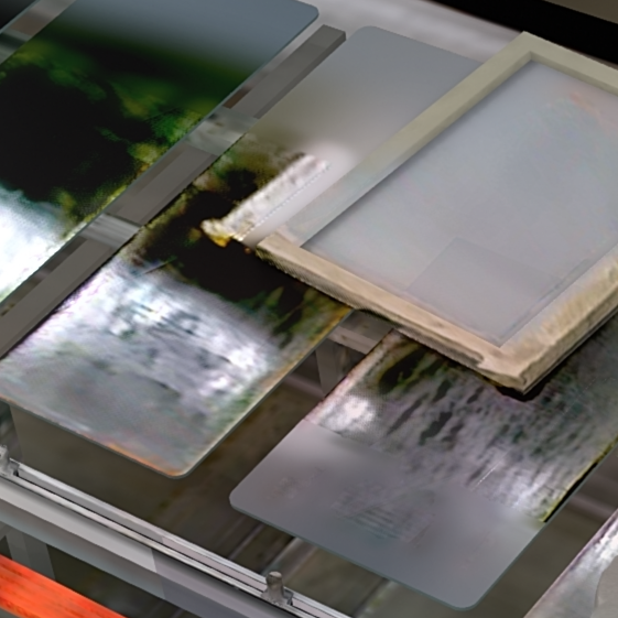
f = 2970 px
The spot at pixel <555, 132> is at a depth of 4.4 meters.
The camera sees the wooden framed screen near <592, 163> at a depth of 4.3 meters.
Measured point to point, the spot at pixel <455, 220> and the wooden framed screen near <592, 163> are 0.2 meters apart.
